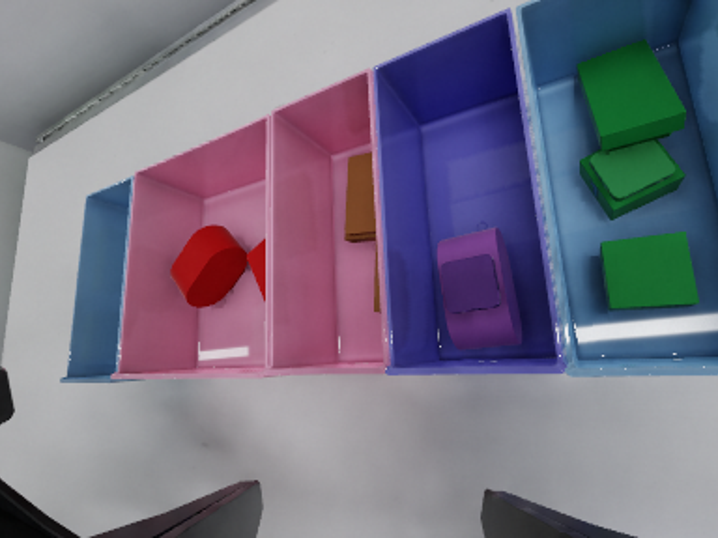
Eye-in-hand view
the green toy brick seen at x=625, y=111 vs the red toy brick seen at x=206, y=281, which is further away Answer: red toy brick
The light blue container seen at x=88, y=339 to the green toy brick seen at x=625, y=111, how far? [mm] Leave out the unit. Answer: 420
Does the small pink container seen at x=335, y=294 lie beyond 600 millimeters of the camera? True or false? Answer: False.
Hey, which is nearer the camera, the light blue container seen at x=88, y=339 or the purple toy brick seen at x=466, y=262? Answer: purple toy brick
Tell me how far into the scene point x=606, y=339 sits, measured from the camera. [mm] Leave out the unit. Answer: 198
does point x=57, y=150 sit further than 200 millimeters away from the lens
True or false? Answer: True.
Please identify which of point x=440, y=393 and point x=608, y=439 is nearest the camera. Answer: point x=608, y=439
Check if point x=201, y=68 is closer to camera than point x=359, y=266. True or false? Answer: False.
